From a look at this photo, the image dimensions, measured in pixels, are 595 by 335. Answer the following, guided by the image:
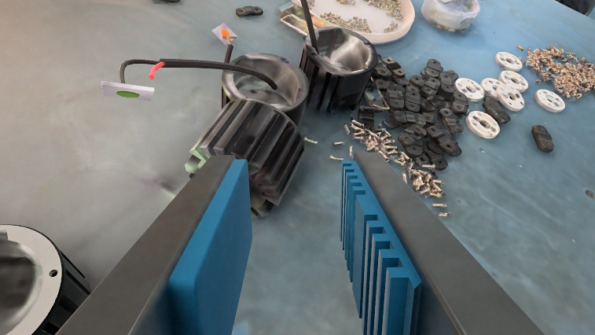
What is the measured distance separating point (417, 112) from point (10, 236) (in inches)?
9.50

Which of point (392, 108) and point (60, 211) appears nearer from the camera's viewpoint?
point (60, 211)

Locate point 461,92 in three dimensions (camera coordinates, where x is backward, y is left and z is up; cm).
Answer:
(-28.7, -13.4, 6.1)

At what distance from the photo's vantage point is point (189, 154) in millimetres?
209

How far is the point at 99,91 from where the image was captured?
22.4cm

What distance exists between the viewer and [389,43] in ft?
1.034

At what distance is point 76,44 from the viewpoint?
0.245m

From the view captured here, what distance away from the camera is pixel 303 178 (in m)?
0.213

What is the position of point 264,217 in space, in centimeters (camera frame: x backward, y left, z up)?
(-19.4, 1.8, -2.8)

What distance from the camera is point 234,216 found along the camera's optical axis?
6.4 centimetres

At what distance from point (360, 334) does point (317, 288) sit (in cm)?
2.9

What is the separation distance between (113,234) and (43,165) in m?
0.058

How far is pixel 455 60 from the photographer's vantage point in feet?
1.044

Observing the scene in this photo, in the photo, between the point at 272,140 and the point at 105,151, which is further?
the point at 105,151

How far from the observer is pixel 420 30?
1.109ft

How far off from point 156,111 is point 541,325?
252 mm

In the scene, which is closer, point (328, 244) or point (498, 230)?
point (328, 244)
